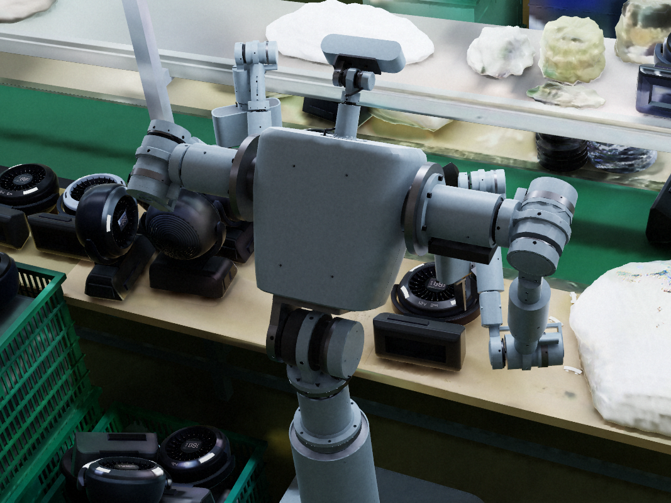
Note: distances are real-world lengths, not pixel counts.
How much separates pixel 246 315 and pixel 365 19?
2.495ft

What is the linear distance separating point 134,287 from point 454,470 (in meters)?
1.08

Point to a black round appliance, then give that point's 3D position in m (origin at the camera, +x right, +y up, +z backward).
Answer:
(199, 233), at (-0.322, 0.042, -2.618)

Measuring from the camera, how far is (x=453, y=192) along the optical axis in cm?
192.5

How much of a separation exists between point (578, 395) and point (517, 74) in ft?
2.39

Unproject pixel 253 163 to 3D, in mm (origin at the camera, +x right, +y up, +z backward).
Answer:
(-152, 164, -2062)

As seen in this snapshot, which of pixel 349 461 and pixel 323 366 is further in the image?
pixel 349 461

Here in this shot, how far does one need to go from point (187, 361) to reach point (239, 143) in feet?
3.52

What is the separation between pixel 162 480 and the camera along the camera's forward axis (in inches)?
99.68

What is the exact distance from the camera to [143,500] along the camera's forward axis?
2490 millimetres

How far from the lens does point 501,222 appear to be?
6.170 feet

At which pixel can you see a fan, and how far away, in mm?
(31,185), 3048 mm

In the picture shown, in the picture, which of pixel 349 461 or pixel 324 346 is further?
pixel 349 461

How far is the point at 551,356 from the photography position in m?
2.17

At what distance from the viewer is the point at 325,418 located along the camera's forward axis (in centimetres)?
213.8

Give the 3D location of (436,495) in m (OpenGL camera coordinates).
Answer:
(0.244, -0.592, -2.703)

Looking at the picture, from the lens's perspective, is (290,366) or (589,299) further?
(589,299)

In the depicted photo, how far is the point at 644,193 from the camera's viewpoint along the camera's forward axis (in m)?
2.93

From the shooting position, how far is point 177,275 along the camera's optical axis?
8.974 feet
